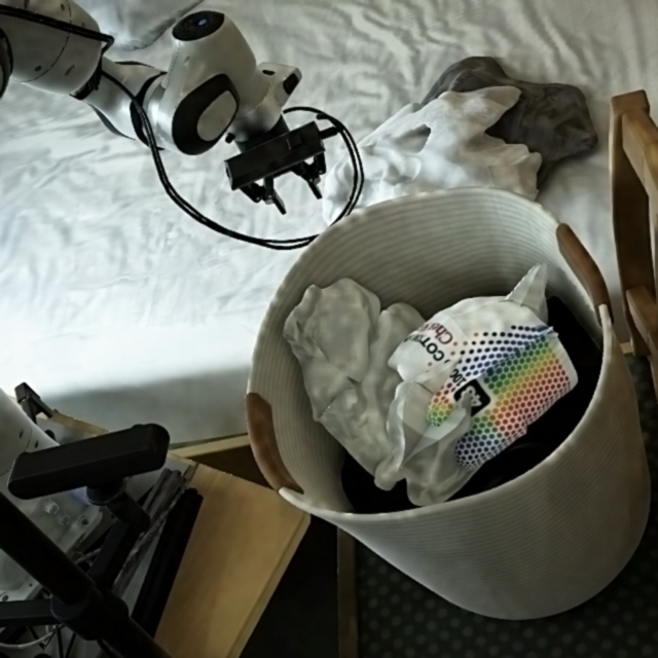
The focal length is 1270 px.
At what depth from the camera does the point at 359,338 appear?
1463 millimetres

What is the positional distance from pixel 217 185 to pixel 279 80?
44.9 centimetres

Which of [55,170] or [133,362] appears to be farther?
[55,170]

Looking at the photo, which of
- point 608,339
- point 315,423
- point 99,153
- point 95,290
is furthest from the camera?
point 99,153

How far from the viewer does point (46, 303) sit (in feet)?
6.87

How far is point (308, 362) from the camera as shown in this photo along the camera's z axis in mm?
1459

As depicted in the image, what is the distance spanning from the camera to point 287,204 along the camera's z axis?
203.8 cm

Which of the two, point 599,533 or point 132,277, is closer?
point 599,533

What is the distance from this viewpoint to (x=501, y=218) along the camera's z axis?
4.770ft

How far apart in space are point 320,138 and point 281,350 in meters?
0.35

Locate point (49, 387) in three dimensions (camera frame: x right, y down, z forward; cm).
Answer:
(-43.7, 9.1, 198.6)

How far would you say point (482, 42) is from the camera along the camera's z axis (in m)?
2.10

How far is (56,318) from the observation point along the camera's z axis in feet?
6.77

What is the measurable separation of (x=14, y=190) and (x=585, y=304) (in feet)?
4.12

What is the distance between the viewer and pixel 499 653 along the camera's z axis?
1516 mm

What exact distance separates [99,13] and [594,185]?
1071 millimetres

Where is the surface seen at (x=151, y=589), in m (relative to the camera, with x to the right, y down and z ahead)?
(-0.216, 0.317, 1.545)
